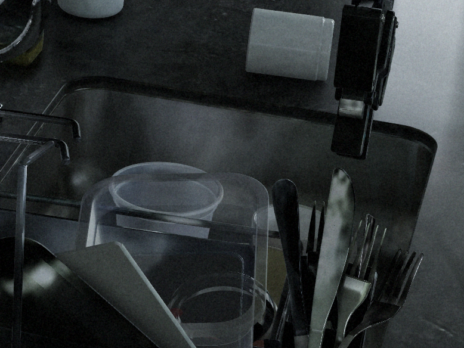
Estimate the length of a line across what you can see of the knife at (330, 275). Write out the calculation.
Physical size ~ 1.7 cm
Endpoints: (316, 273), (341, 277)
Apparent size = sqrt((341 - 316)**2 + (277 - 273)**2) = 25 px
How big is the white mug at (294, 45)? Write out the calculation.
Physical size ~ 8.8 cm
Endpoints: (248, 39), (330, 50)
Apparent size = sqrt((330 - 248)**2 + (50 - 39)**2) = 83 px
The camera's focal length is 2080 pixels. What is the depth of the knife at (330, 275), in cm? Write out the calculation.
Distance from the camera = focal length * physical size / apparent size = 2080 * 1.7 / 25 = 141.4 cm
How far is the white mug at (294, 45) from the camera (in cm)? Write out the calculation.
Distance from the camera = focal length * physical size / apparent size = 2080 * 8.8 / 83 = 220.5 cm
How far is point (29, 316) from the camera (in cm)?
134.5
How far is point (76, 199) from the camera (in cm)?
222.8
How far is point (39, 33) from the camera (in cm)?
209.7
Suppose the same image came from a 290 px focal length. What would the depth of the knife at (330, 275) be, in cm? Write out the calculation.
Distance from the camera = focal length * physical size / apparent size = 290 * 1.7 / 25 = 19.7 cm
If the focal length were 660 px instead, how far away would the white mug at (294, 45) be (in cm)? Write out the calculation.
Distance from the camera = focal length * physical size / apparent size = 660 * 8.8 / 83 = 70.0 cm
